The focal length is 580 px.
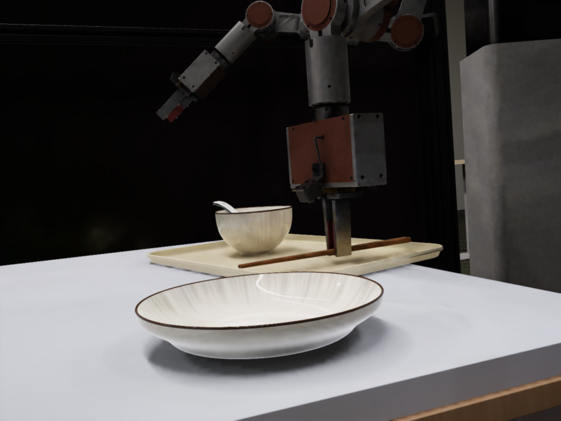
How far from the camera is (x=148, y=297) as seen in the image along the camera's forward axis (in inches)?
18.02

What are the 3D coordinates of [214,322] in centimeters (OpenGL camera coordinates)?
(-5.2, -9.0, -46.7)

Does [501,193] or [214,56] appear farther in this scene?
[214,56]

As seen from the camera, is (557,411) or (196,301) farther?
(557,411)

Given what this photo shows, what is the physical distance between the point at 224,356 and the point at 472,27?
2.317 feet

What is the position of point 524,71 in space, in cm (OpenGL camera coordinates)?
(33.5, 19.0, -80.2)

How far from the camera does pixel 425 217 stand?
2.064 m

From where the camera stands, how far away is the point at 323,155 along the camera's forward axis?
0.715m

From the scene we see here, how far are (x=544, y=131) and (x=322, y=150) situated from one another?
328 millimetres

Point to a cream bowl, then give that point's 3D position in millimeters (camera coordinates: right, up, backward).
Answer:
(263, 232), at (-25, -32, -833)

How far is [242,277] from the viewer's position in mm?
526

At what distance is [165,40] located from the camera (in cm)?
163.0

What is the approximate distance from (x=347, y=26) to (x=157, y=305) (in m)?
0.439

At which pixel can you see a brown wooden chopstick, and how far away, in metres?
(278,261), 0.695 metres

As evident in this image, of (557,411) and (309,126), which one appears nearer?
(309,126)

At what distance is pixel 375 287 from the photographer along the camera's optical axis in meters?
0.447

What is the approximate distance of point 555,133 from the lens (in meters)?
0.807

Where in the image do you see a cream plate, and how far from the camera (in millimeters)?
[288, 315], 468 millimeters

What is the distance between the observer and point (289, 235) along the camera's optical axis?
101.8 centimetres

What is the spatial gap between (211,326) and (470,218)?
59.7 cm
